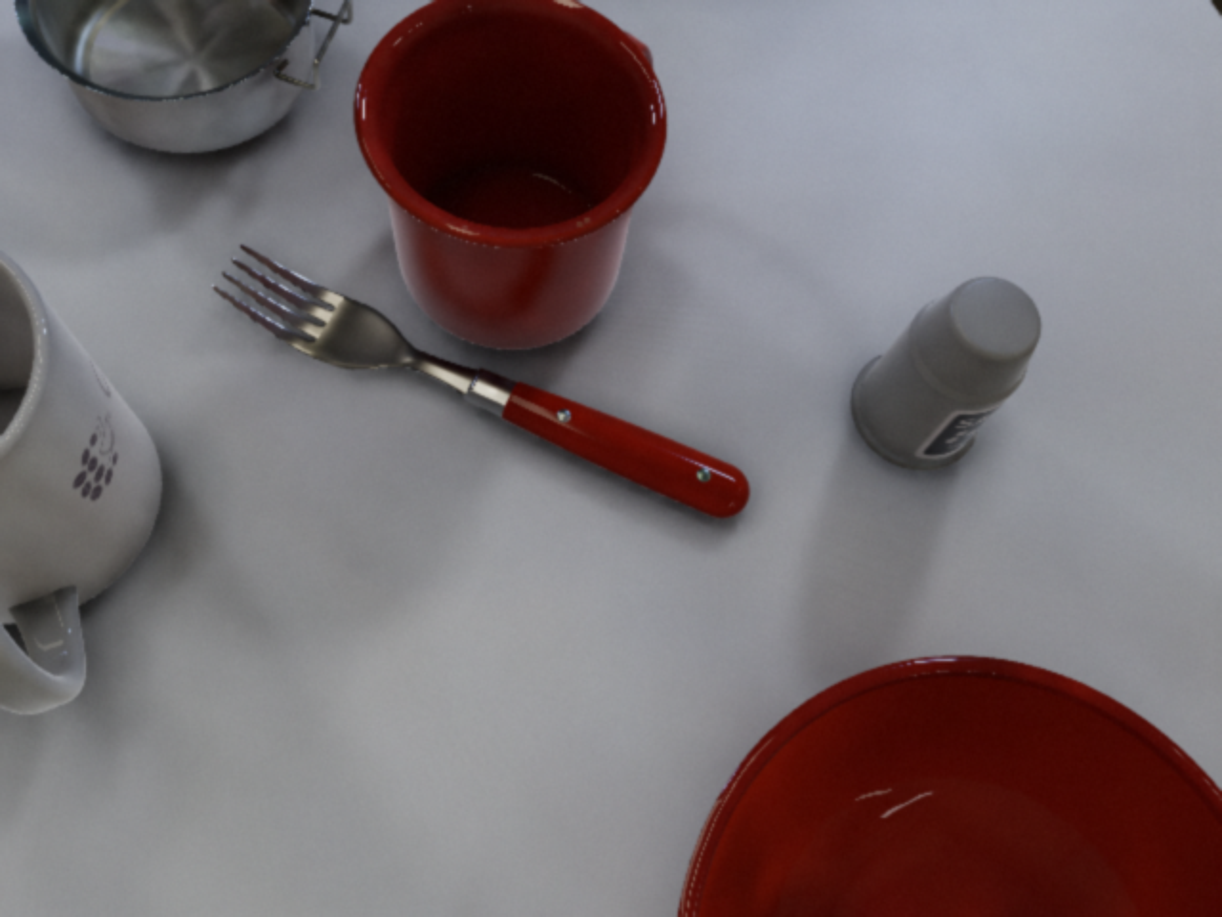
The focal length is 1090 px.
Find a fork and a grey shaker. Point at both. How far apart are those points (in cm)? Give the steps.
Fork: at (522, 404), depth ≈ 36.5 cm
Grey shaker: at (942, 381), depth ≈ 33.4 cm
Offset across the image ≈ 13.1 cm
Depth offset = 36.5 - 33.4 = 3.1 cm
Straight-line distance = sqrt(offset across the image^2 + depth offset^2) = sqrt(13.1^2 + 3.1^2) = 13.5 cm
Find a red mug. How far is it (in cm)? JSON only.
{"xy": [550, 174], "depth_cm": 40.7}
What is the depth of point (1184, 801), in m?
0.30
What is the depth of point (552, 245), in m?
0.31
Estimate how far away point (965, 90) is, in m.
0.44
